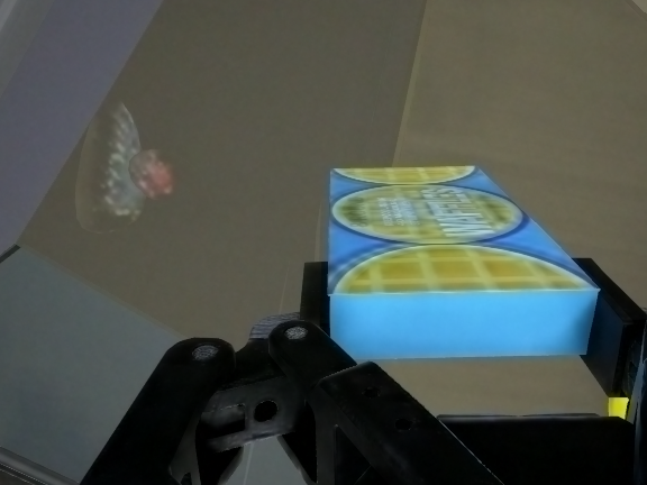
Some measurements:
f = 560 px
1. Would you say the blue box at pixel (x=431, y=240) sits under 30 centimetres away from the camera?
yes
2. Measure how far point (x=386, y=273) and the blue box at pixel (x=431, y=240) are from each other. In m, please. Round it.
0.03 metres
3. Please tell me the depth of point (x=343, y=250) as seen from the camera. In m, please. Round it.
0.16 metres
